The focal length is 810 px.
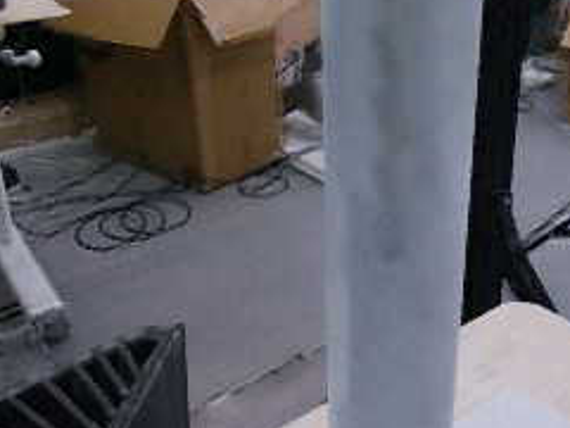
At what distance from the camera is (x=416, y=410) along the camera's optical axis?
0.109 meters

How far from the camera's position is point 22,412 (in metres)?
0.080

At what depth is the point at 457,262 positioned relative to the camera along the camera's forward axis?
102mm

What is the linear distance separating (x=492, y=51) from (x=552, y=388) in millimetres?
795

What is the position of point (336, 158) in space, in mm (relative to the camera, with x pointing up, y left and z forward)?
(7, -6, 97)

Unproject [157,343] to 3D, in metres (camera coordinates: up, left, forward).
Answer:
(-0.014, 0.014, 0.092)

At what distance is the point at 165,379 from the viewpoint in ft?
0.291

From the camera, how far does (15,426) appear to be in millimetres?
82

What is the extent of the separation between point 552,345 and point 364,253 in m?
0.482

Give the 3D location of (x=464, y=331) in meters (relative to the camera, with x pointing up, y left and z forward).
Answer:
(-0.082, -0.126, 0.562)

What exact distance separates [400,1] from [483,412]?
41.4 cm

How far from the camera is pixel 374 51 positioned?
0.286ft

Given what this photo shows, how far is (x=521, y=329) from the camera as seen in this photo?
0.560m

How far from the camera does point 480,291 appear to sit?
1.399m

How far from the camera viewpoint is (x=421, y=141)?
91mm
